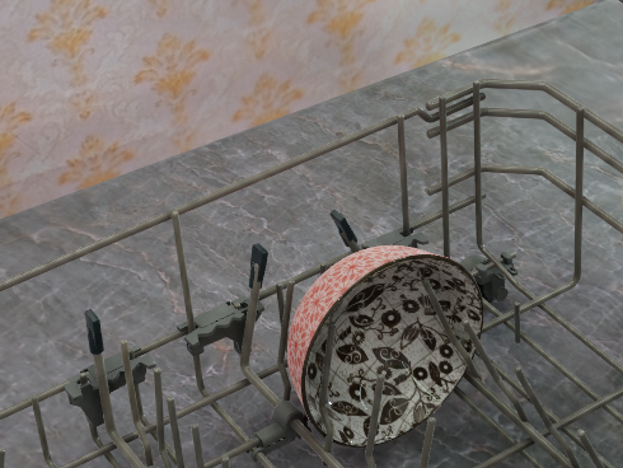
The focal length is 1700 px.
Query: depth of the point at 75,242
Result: 1148 millimetres.
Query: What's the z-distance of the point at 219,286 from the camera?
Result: 1099 millimetres.
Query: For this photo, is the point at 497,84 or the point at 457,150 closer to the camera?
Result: The point at 497,84.
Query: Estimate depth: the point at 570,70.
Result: 1263 millimetres.
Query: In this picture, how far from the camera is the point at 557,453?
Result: 900 millimetres.
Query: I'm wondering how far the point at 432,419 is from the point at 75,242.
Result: 402 millimetres.
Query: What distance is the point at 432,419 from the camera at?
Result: 820 millimetres.
